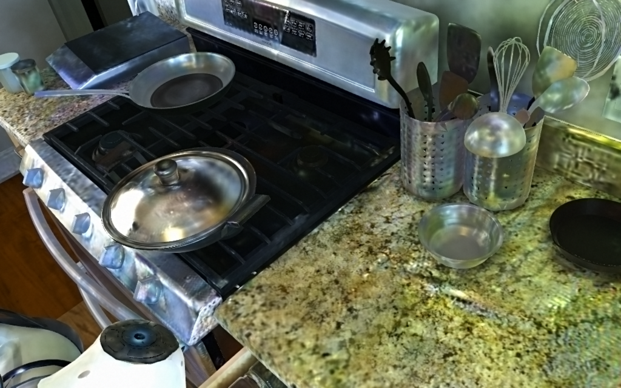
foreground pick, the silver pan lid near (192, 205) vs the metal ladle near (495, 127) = metal ladle
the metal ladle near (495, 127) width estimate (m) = 0.084
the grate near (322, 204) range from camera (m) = 1.015
